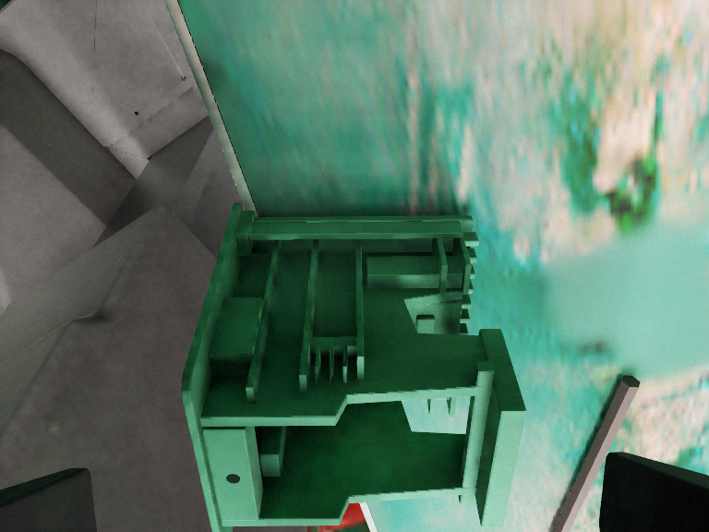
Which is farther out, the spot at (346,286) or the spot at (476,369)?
The spot at (346,286).
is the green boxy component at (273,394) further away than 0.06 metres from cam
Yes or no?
Yes.
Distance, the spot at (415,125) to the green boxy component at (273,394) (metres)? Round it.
0.07 metres.
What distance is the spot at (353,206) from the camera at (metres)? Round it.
0.15 metres.
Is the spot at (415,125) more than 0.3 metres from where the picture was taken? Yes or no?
No.
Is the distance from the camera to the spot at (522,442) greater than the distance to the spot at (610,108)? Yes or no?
Yes.
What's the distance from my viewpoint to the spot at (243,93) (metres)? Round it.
0.13 metres.
